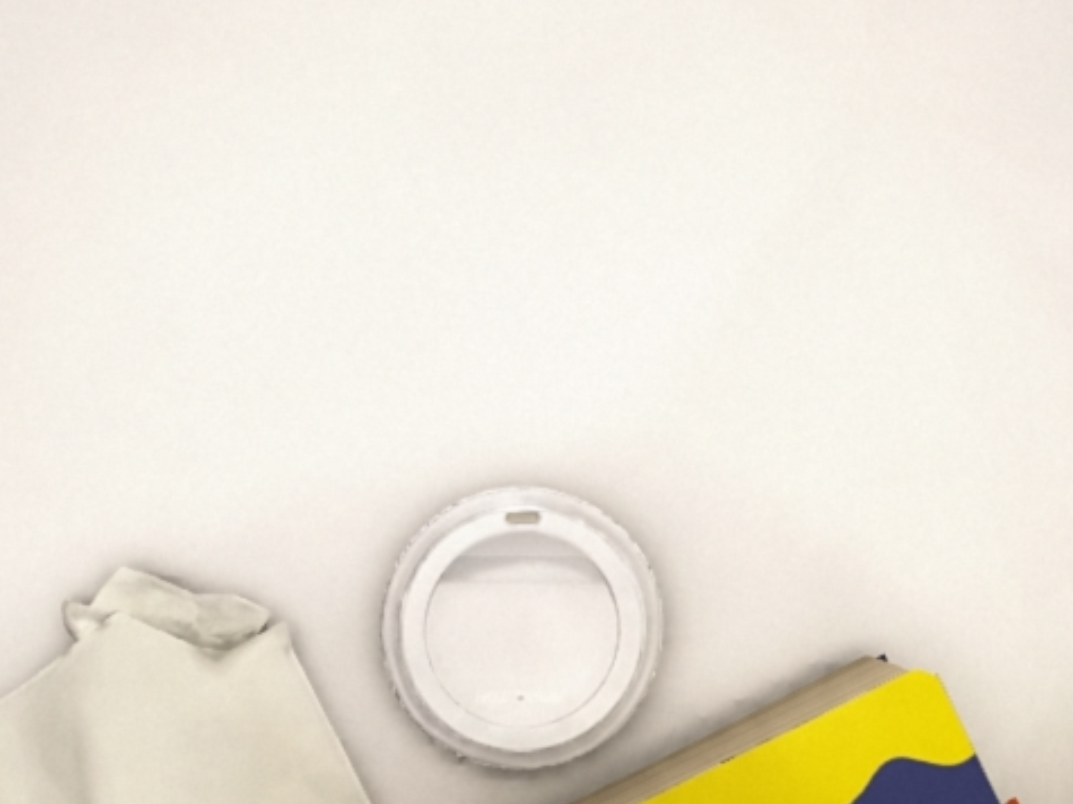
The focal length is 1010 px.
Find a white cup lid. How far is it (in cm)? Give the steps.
Location: (536, 665)
Edge pixels: (420, 728), (621, 527)
Apparent span = sqrt((621 - 420)^2 + (728 - 527)^2) = 284 px
Real span ≈ 9.0 cm
Depth = focal length * real span / apparent span = 1010 * 9.0 / 284 = 32.0 cm
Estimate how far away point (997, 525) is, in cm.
33.4
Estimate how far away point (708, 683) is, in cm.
33.0
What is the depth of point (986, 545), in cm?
33.4
